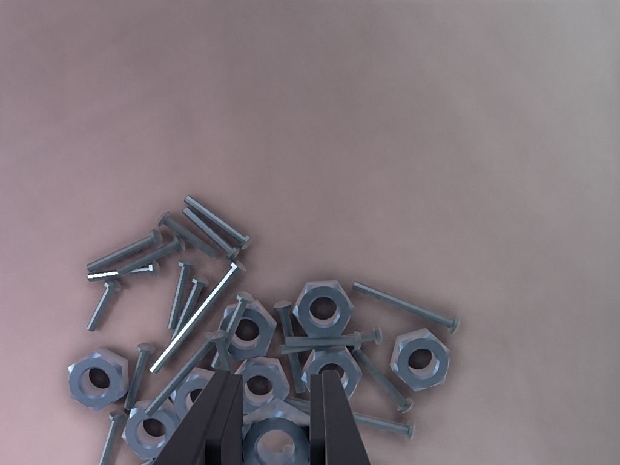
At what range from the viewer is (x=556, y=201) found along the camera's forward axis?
0.22 m

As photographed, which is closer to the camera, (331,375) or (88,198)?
(331,375)

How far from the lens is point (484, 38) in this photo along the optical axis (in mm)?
215

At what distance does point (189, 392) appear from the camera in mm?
214

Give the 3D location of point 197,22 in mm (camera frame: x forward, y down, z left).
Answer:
(213, -70, 37)

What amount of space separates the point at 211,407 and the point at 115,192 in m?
0.10

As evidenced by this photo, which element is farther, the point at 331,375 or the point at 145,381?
the point at 145,381

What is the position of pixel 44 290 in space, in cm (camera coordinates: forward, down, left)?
(22.0, 2.0, 9.1)

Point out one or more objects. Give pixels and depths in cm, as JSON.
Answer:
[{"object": "screw", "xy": [94, 321], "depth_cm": 21.8}, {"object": "nut", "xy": [323, 289], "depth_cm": 21.1}]

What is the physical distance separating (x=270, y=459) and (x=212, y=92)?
0.390 feet

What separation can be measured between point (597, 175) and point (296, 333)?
0.12 m

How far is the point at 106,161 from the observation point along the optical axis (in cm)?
21.7

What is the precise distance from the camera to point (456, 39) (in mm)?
214

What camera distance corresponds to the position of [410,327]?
222mm

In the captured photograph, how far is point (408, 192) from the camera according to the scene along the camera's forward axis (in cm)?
21.8

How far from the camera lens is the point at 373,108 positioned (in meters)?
0.22

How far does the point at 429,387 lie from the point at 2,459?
5.96 inches

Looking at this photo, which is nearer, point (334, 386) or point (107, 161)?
point (334, 386)
